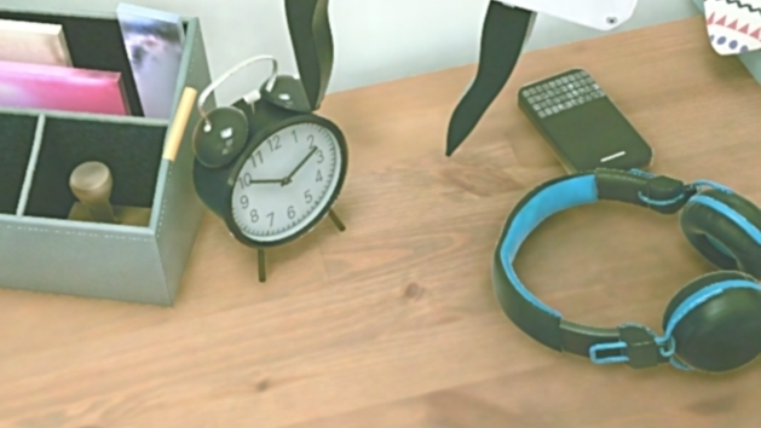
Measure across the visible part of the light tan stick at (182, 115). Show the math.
True size ≈ 4.7 cm
Opposite edges: (168, 158), (191, 88)
Size in pixels = √((191 − 168)² + (158 − 88)²) = 74 px
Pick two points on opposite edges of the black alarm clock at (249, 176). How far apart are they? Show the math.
True size ≈ 9.5 cm
Opposite edges: (206, 207), (329, 119)
Size in pixels = √((329 − 206)² + (207 − 119)²) = 151 px
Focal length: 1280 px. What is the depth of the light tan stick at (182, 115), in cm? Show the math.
Depth = focal length × true size ÷ size in pixels = 1280 × 4.7 ÷ 74 = 81.3 cm
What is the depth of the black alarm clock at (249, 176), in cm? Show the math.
Depth = focal length × true size ÷ size in pixels = 1280 × 9.5 ÷ 151 = 80.5 cm
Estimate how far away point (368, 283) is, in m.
0.82
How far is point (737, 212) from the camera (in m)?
0.76
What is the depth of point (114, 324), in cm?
81.8
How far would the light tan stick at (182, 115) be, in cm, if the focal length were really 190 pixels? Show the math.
Depth = focal length × true size ÷ size in pixels = 190 × 4.7 ÷ 74 = 12.1 cm
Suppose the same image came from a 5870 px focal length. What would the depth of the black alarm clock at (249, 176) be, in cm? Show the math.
Depth = focal length × true size ÷ size in pixels = 5870 × 9.5 ÷ 151 = 369.3 cm
